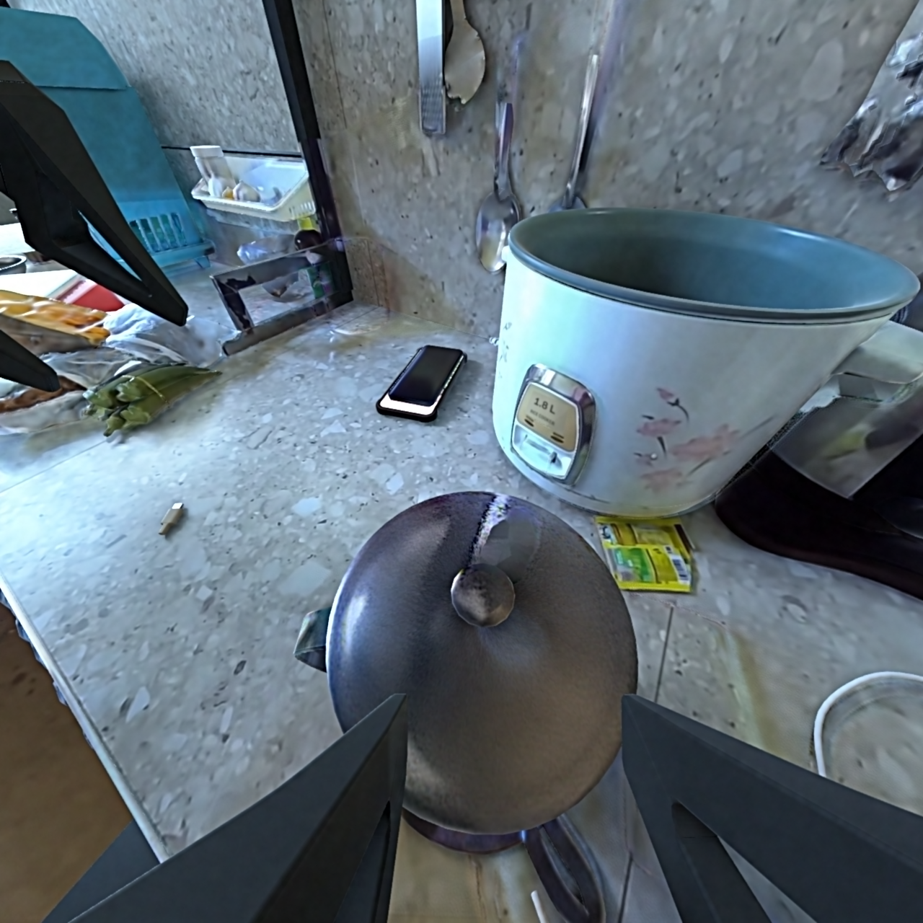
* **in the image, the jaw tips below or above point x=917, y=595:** below
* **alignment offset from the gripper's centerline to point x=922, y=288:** right: 312mm and up: 176mm
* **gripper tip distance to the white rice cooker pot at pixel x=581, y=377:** 198mm
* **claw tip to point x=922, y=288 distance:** 391mm
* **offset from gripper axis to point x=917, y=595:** right: 355mm and down: 51mm
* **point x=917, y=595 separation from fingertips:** 408mm
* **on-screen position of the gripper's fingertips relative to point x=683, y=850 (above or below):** above
